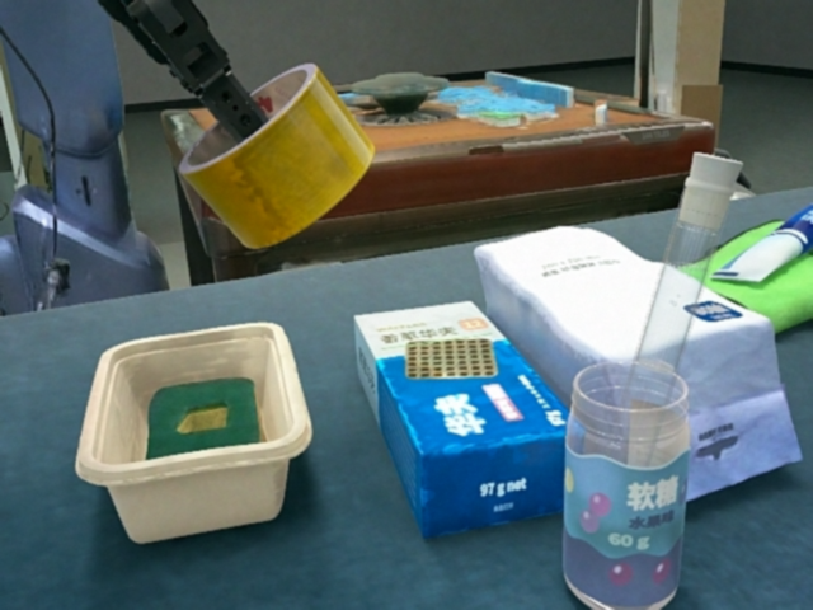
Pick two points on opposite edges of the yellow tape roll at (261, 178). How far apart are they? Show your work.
Actual size ≈ 8.6 cm
Edges: (215, 212), (346, 106)
Size in pixels = √((346 − 215)² + (212 − 106)²) = 169 px
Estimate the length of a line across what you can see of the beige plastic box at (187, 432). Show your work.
Actual size ≈ 12.5 cm
Edges: (77, 453), (307, 410)
Size in pixels = √((307 − 77)² + (453 − 410)²) = 234 px
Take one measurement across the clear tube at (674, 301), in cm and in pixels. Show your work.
Actual size ≈ 2.0 cm
Edges: (651, 294), (698, 308)
Size in pixels = √((698 − 651)² + (308 − 294)²) = 49 px
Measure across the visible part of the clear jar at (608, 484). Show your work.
Actual size ≈ 5.5 cm
Edges: (564, 483), (687, 487)
Size in pixels = √((687 − 564)² + (487 − 483)²) = 123 px
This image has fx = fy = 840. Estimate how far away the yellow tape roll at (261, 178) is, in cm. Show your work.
Distance from the camera = focal length × actual size ÷ size in pixels = 840 × 8.6 ÷ 169 = 42.7 cm
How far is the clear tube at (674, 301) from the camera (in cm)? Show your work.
Distance from the camera = focal length × actual size ÷ size in pixels = 840 × 2.0 ÷ 49 = 34.3 cm
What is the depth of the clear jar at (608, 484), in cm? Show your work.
Distance from the camera = focal length × actual size ÷ size in pixels = 840 × 5.5 ÷ 123 = 37.6 cm
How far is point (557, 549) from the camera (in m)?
0.45
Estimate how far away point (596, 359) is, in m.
0.47
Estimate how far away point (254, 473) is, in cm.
45.9
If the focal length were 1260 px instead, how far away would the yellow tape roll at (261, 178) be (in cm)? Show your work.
Distance from the camera = focal length × actual size ÷ size in pixels = 1260 × 8.6 ÷ 169 = 64.1 cm
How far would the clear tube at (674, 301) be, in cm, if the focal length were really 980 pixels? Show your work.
Distance from the camera = focal length × actual size ÷ size in pixels = 980 × 2.0 ÷ 49 = 40.0 cm
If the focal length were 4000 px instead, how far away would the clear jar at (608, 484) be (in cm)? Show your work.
Distance from the camera = focal length × actual size ÷ size in pixels = 4000 × 5.5 ÷ 123 = 178.9 cm
